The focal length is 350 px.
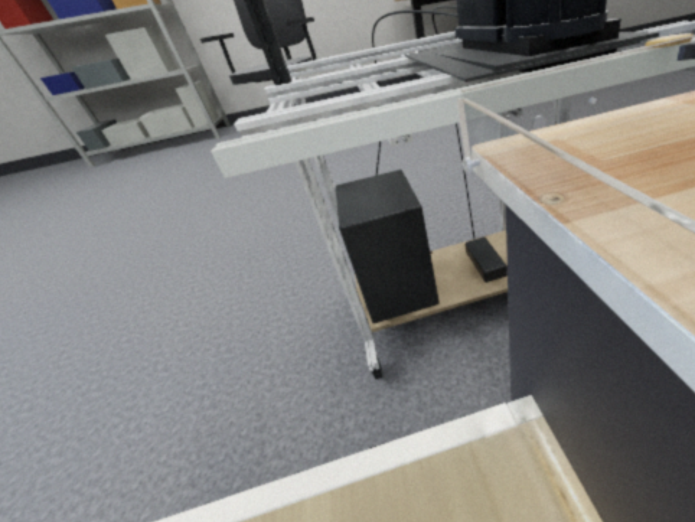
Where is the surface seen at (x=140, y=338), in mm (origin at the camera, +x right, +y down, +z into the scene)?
(-557, 217, 1183)

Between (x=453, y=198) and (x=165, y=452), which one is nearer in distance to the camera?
(x=165, y=452)

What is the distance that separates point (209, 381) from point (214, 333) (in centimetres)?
17.2

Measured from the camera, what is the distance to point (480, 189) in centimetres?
131.6

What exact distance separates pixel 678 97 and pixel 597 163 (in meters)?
0.089

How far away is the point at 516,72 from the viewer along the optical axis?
299 millimetres

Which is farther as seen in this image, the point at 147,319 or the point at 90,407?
the point at 147,319

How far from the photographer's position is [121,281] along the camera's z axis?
4.955 feet

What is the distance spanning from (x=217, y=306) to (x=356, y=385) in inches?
23.28

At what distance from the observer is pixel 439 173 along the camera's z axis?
5.053 feet

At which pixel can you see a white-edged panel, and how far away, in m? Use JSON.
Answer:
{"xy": [238, 506], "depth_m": 0.181}

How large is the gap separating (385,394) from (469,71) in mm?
646

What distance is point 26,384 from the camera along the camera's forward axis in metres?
1.168

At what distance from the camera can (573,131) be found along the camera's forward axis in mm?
135

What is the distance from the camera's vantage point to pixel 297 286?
3.794 feet

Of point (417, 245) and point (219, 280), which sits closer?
point (417, 245)

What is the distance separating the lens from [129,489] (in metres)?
0.791

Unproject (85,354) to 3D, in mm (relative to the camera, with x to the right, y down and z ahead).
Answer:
(-698, 257, 1200)
